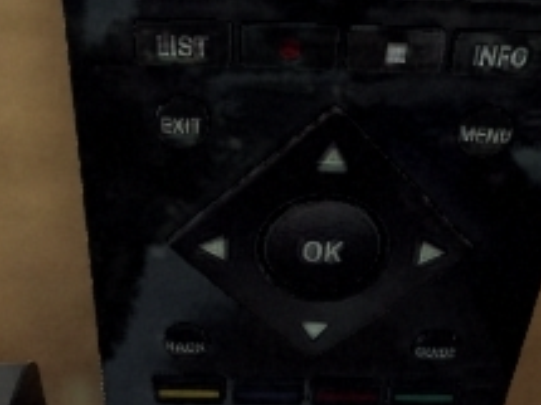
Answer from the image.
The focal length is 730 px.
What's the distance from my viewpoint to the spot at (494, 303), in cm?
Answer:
~9.0 cm
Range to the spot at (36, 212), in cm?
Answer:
~11.3 cm
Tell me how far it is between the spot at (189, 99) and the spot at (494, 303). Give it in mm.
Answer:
~45 mm
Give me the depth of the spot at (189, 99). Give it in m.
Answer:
~0.073 m
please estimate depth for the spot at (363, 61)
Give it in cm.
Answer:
~7.1 cm
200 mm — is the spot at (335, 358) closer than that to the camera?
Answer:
Yes
